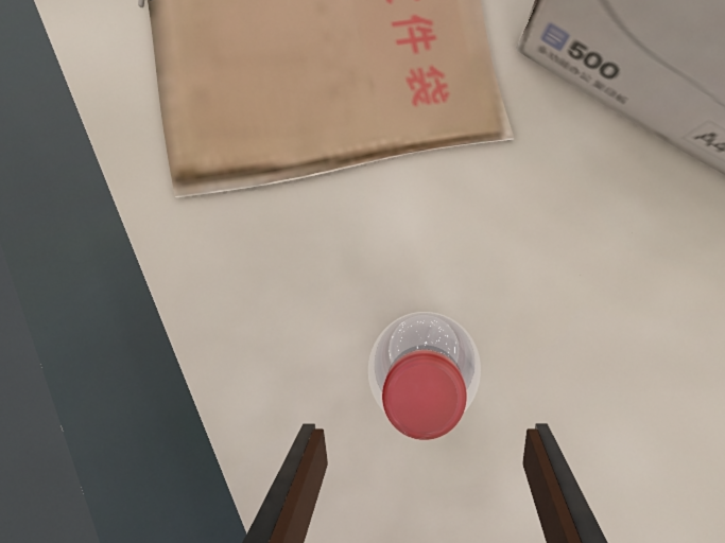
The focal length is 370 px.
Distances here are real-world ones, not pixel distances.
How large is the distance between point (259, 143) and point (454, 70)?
0.22m

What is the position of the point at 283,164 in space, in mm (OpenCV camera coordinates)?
(-70, -107, 396)

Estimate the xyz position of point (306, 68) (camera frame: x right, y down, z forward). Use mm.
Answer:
(-49, -212, 407)

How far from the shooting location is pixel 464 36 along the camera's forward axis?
380 millimetres

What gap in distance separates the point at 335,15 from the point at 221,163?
7.82 inches

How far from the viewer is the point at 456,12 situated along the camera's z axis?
38.5 centimetres

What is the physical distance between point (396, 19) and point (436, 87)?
0.09 meters

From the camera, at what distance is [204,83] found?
425 mm

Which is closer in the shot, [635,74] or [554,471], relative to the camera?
[554,471]

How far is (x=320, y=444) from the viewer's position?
113mm

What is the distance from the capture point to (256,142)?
1.329 feet

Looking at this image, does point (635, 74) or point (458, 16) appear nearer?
point (635, 74)

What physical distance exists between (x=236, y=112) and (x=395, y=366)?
0.37 metres

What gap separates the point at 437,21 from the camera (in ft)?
1.27

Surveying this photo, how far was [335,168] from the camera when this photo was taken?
0.39 m

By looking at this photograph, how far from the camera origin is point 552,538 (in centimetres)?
8.2

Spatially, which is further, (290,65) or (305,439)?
(290,65)
